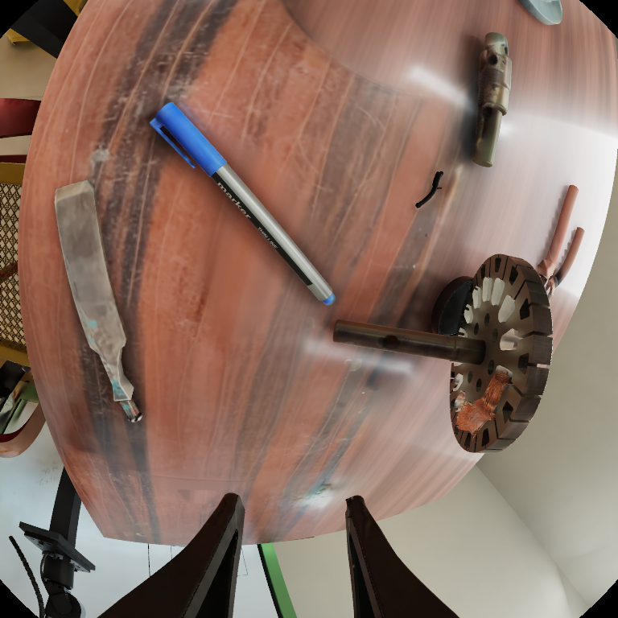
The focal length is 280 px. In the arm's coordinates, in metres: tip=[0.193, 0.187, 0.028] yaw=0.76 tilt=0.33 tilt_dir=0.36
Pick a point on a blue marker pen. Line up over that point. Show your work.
Blue marker pen: at (269, 223)
Spot straight below the gripper: (251, 356)
Gap right in the image ≈ 0.015 m
Gap up in the image ≈ 0.084 m
Image right, in the arm's axes = (cos(yaw), sin(yaw)) = (cos(0.76), sin(0.76)) = (0.725, 0.689)
Image up, in the arm's axes = (-sin(yaw), cos(yaw)) = (-0.689, 0.725)
Move = gap right * image right + gap up * image up = 0.015 * (0.725, 0.689) + 0.084 * (-0.689, 0.725) = (-0.047, 0.071) m
Target = tip + move = (0.193, 0.187) + (-0.047, 0.071) = (0.146, 0.258) m
Length of the move = sqrt((-0.047)^2 + 0.071^2) = 0.085 m
Already lined up (within 0.02 m)? 0.085 >= 0.02, so no
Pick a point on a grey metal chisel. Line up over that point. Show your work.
Grey metal chisel: at (77, 245)
Spot straight below the gripper: (251, 356)
Gap right in the image ≈ -0.090 m
Gap up in the image ≈ 0.087 m
Image right, in the arm's axes = (cos(yaw), sin(yaw)) = (cos(0.76), sin(0.76)) = (0.725, 0.689)
Image up, in the arm's axes = (-sin(yaw), cos(yaw)) = (-0.689, 0.725)
Move = gap right * image right + gap up * image up = -0.090 * (0.725, 0.689) + 0.087 * (-0.689, 0.725) = (-0.125, 0.001) m
Target = tip + move = (0.193, 0.187) + (-0.125, 0.001) = (0.068, 0.188) m
Length of the move = sqrt((-0.125)^2 + 0.001^2) = 0.125 m
Already lined up (within 0.02 m)? 0.125 >= 0.02, so no
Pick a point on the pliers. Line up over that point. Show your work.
Pliers: at (556, 245)
Spot straight below the gripper: (251, 356)
Gap right in the image ≈ 0.324 m
Gap up in the image ≈ 0.070 m
Image right, in the arm's axes = (cos(yaw), sin(yaw)) = (cos(0.76), sin(0.76)) = (0.725, 0.689)
Image up, in the arm's axes = (-sin(yaw), cos(yaw)) = (-0.689, 0.725)
Move = gap right * image right + gap up * image up = 0.324 * (0.725, 0.689) + 0.070 * (-0.689, 0.725) = (0.187, 0.274) m
Target = tip + move = (0.193, 0.187) + (0.187, 0.274) = (0.380, 0.461) m
Length of the move = sqrt(0.187^2 + 0.274^2) = 0.332 m
Already lined up (within 0.02 m)? 0.332 >= 0.02, so no
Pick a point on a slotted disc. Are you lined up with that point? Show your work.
Slotted disc: at (519, 327)
Spot straight below the gripper: (251, 356)
Gap right in the image ≈ 0.118 m
Gap up in the image ≈ 0.048 m
Image right, in the arm's axes = (cos(yaw), sin(yaw)) = (cos(0.76), sin(0.76)) = (0.725, 0.689)
Image up, in the arm's axes = (-sin(yaw), cos(yaw)) = (-0.689, 0.725)
Move = gap right * image right + gap up * image up = 0.118 * (0.725, 0.689) + 0.048 * (-0.689, 0.725) = (0.052, 0.116) m
Target = tip + move = (0.193, 0.187) + (0.052, 0.116) = (0.245, 0.303) m
Length of the move = sqrt(0.052^2 + 0.116^2) = 0.127 m
Lined up (within 0.02 m)? 0.127 >= 0.02, so no
